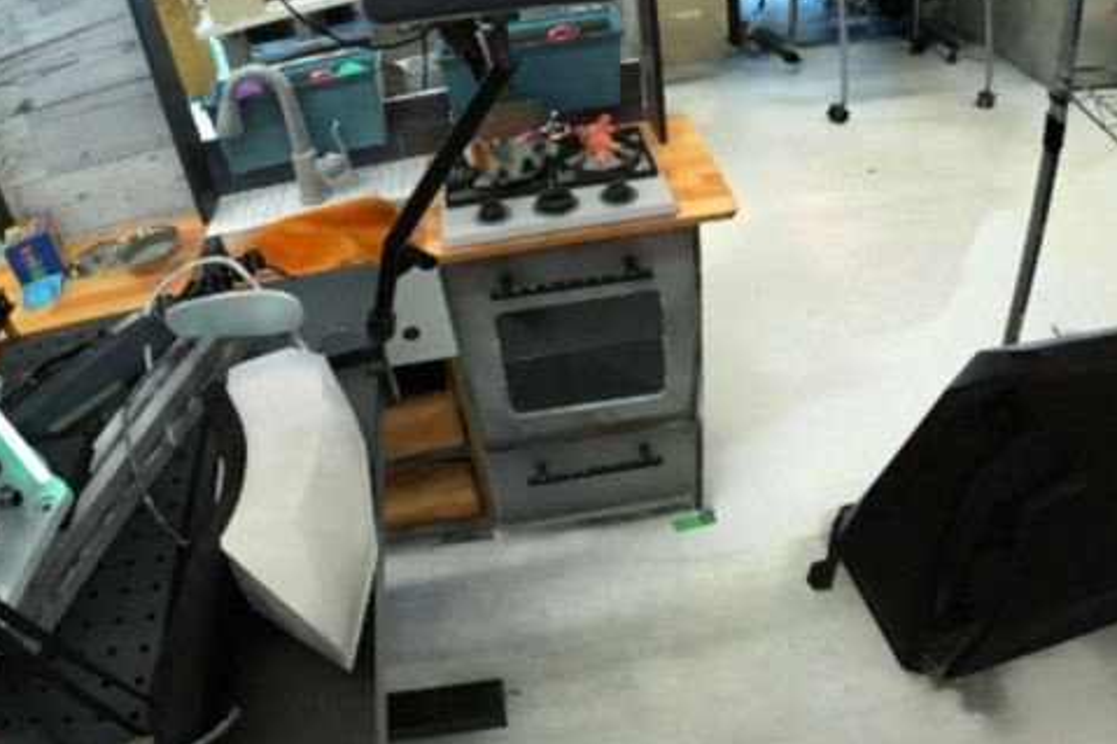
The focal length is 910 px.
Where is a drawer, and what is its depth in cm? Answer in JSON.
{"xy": [579, 483], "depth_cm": 141.5}
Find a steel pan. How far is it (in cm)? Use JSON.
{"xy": [145, 253], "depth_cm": 123.8}
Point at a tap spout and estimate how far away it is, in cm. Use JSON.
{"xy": [299, 134], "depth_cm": 119.2}
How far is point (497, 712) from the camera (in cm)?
122.1
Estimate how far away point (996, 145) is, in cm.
223.2
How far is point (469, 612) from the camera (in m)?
1.399
